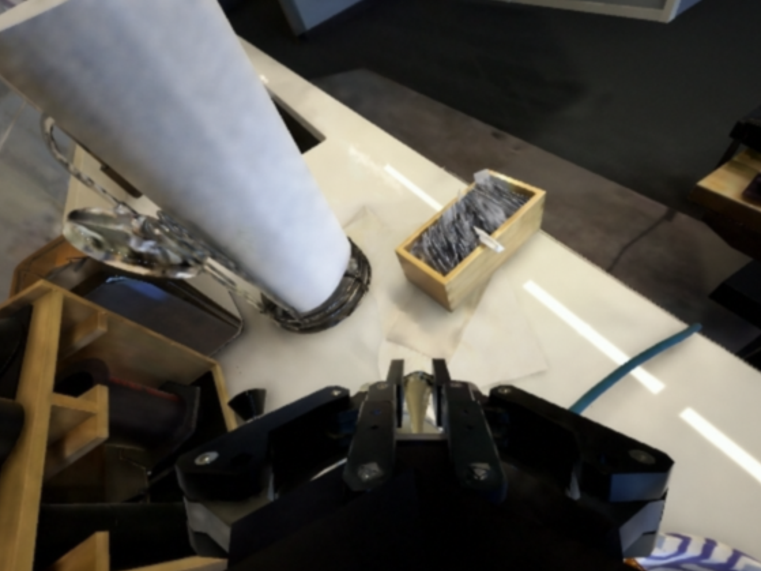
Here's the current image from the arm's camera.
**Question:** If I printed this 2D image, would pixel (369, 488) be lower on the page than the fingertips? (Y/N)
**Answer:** Y

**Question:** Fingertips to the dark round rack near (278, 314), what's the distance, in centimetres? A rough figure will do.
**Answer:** 30

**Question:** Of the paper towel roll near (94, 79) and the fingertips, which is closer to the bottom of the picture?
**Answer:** the fingertips

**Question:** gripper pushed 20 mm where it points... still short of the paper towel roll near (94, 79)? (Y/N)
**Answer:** Y

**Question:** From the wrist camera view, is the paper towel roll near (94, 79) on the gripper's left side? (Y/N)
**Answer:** Y

